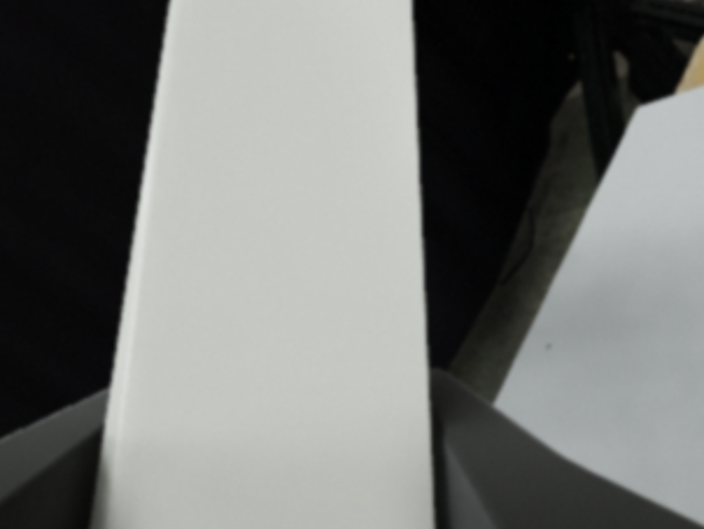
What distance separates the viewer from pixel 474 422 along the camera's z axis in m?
0.070

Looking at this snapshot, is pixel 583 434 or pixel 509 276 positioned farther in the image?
pixel 509 276

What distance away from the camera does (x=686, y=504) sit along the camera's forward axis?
36.5cm

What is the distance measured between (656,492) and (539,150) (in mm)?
1495

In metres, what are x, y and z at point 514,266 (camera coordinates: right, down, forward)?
(0.314, 0.005, 1.830)

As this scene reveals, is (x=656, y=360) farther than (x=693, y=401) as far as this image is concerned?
Yes

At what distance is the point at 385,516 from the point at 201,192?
32 mm

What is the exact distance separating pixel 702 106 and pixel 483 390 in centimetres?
116.9

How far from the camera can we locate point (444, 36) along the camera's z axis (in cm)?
173.3

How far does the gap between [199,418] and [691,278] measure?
1.365 ft

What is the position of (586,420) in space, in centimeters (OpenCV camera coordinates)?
(11.0, 7.3, 44.1)

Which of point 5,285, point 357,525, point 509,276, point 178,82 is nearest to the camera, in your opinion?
point 357,525

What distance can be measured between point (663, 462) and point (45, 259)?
1125mm

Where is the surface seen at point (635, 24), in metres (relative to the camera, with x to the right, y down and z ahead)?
(0.434, -0.367, 1.454)

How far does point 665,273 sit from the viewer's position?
465 millimetres

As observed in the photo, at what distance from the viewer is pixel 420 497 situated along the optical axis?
0.065 metres

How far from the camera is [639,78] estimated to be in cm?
150.6

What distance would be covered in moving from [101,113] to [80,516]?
1.409 m

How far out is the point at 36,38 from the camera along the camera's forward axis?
1.375 metres

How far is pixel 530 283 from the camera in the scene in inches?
69.49

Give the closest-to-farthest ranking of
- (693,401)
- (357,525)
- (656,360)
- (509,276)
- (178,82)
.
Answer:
(357,525)
(178,82)
(693,401)
(656,360)
(509,276)

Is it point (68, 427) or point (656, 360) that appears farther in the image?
point (656, 360)

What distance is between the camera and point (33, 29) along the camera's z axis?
4.520ft
